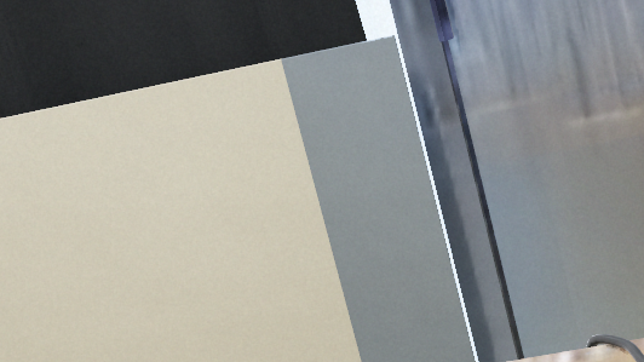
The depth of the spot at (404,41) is 2.47 m.
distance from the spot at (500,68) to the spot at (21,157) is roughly 0.60 m
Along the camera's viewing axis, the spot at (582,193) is 2.52 m out.
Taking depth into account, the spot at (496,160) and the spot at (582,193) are 0.11 m apart.
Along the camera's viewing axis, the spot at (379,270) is 2.50 m out.
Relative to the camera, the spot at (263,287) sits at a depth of 2.53 m.
